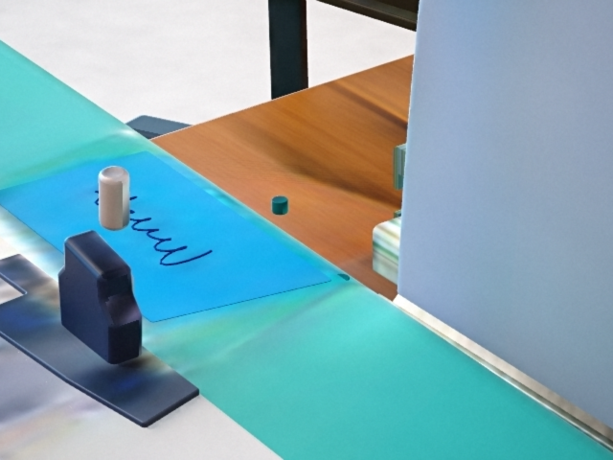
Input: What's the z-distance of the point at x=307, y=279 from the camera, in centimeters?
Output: Approximately 74.9 centimetres.
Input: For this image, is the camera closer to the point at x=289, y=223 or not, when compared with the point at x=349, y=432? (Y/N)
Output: N.
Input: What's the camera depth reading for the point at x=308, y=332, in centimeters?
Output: Approximately 72.4 centimetres.
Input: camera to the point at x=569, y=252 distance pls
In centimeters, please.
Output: Approximately 68.8 centimetres.
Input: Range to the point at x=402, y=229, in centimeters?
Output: Approximately 74.5 centimetres.
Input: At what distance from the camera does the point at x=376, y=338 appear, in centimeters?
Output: Approximately 72.0 centimetres.
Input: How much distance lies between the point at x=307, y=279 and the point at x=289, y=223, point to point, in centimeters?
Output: Approximately 13.1 centimetres.
